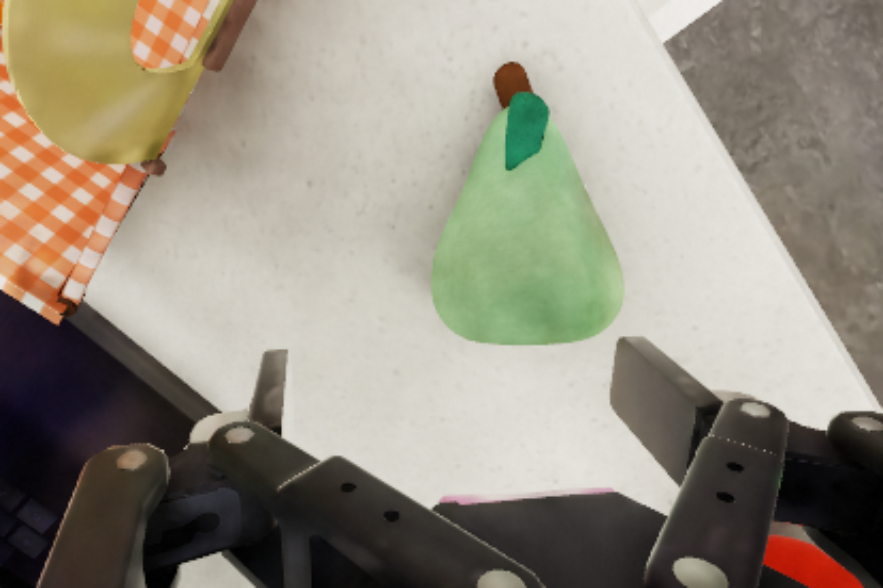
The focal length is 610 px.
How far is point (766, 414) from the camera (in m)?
0.119
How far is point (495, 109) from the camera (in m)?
0.220
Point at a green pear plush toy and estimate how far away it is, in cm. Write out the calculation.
Location: (555, 275)
Opposite edges: (435, 252), (583, 184)
Apparent size = sqrt((583 - 435)^2 + (252 - 184)^2) = 163 px
Real size: about 5.3 cm
Depth = focal length * real size / apparent size = 610 * 5.3 / 163 = 19.8 cm
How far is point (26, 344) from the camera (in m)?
0.260
